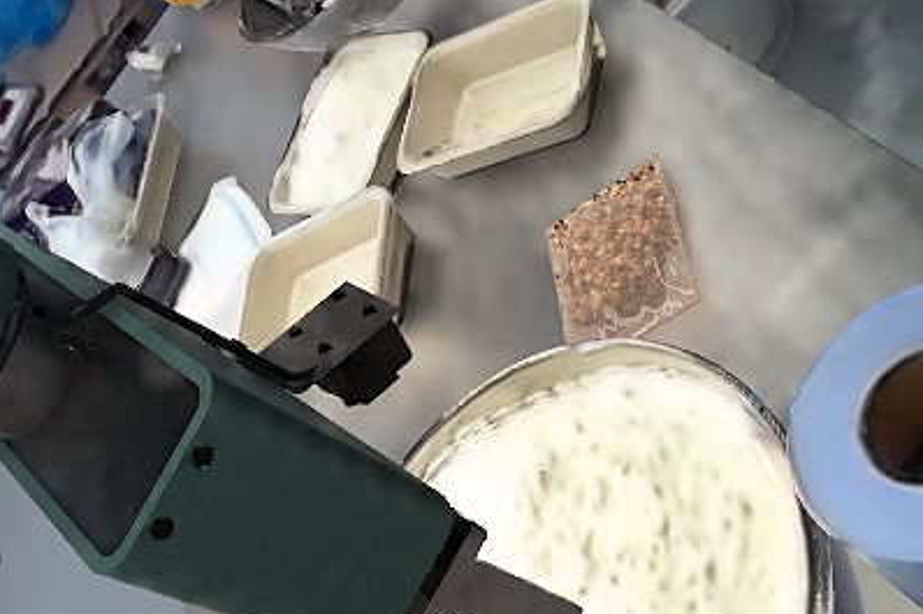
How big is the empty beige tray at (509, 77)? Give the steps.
Actual size ~ 17.7 cm
Edges: (405, 122), (604, 53)
Apparent size = sqrt((604 - 405)**2 + (122 - 53)**2) = 211 px
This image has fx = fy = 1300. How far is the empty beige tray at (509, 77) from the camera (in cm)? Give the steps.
Distance = focal length * actual size / apparent size = 1300 * 17.7 / 211 = 109.1 cm
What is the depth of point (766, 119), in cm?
86.8
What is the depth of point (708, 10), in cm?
198.8
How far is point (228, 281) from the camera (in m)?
1.28
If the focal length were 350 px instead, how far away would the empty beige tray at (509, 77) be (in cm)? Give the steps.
Distance = focal length * actual size / apparent size = 350 * 17.7 / 211 = 29.4 cm
